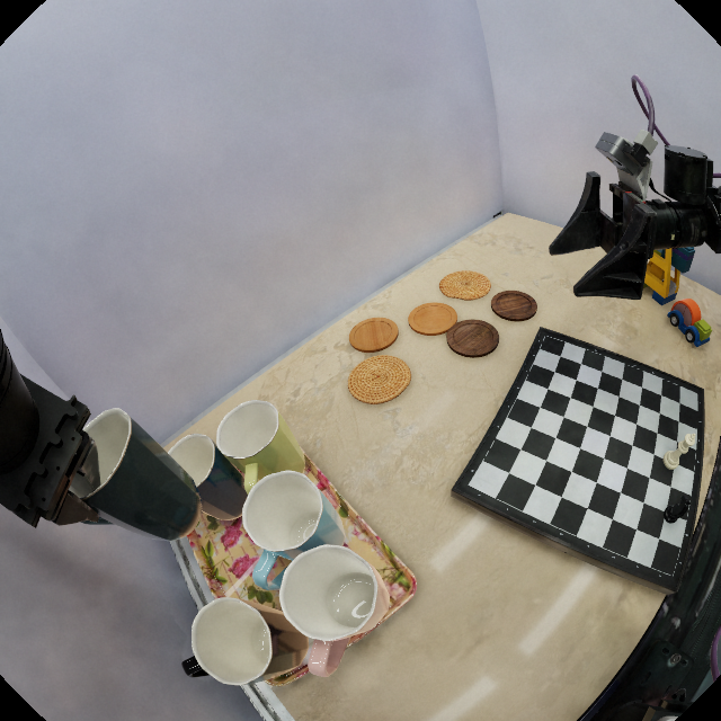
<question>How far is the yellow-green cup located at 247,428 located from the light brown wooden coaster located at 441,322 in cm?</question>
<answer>37.2 cm</answer>
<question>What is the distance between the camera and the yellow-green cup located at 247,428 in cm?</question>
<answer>40.3 cm</answer>
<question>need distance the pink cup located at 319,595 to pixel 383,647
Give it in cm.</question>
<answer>9.2 cm</answer>
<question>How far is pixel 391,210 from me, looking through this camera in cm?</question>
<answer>65.7 cm</answer>
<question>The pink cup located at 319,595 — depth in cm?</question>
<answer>27.6 cm</answer>
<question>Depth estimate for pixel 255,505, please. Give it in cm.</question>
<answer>29.8 cm</answer>
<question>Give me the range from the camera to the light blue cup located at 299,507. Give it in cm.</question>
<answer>35.3 cm</answer>
